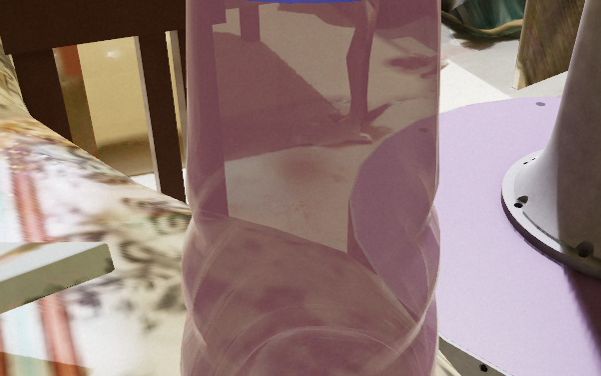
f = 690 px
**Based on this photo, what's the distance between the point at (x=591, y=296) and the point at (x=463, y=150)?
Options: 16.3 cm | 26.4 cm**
26.4 cm

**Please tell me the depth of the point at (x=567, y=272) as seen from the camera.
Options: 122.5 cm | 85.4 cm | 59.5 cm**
59.5 cm

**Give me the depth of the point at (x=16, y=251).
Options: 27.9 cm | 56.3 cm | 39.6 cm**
27.9 cm

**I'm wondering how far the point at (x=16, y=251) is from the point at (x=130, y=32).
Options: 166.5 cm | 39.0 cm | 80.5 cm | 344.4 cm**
39.0 cm

